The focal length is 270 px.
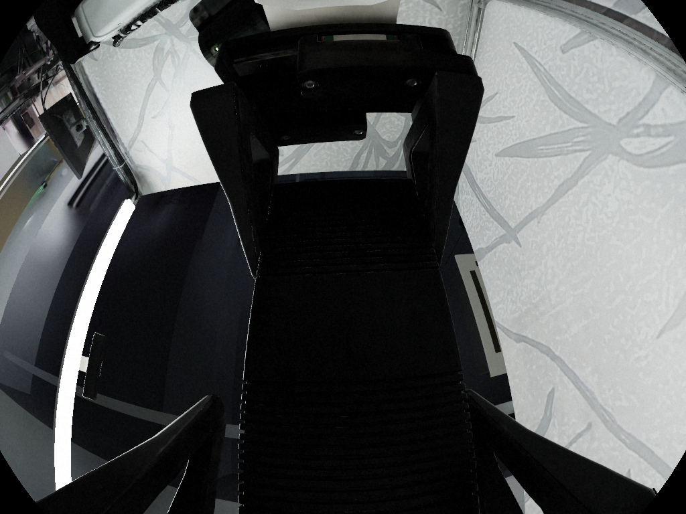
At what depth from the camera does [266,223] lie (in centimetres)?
10.8

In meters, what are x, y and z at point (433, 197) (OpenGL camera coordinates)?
(0.033, 0.022, -0.095)

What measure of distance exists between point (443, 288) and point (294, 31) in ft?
0.37

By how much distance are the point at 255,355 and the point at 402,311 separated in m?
0.05

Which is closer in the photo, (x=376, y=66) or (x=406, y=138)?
(x=376, y=66)

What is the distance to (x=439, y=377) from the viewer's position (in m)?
0.07

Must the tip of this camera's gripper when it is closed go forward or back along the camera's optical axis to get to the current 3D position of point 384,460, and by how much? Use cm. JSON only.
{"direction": "back", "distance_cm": 2.9}

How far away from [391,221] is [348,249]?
0.02m

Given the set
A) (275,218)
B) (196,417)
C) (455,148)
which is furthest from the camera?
(275,218)

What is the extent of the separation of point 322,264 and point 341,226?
0.064 feet

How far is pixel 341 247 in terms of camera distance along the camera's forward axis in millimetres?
99

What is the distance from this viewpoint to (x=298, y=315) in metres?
0.08

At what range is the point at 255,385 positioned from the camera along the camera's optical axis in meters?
0.07

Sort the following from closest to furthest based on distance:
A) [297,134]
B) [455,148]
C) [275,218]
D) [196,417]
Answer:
[196,417] < [455,148] < [275,218] < [297,134]

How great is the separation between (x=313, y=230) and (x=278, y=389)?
0.197 feet

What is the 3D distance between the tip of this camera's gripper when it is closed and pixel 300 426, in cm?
2.7

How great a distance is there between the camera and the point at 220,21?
12.2 cm

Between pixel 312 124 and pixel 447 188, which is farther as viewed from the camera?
pixel 312 124

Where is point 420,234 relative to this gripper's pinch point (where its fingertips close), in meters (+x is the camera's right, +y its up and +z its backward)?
(0.031, 0.066, -0.017)

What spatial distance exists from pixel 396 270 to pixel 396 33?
0.312ft

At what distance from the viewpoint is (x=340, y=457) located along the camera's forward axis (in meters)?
0.06

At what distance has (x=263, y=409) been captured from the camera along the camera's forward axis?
0.217ft

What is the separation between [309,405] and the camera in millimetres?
68

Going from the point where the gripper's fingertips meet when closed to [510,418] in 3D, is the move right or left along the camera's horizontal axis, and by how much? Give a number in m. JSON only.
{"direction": "right", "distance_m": 0.052}

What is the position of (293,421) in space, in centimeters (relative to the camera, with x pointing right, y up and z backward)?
(-1.3, -4.5, -6.4)

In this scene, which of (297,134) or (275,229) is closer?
(275,229)

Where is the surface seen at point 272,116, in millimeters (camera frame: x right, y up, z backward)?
(-35, 70, -120)
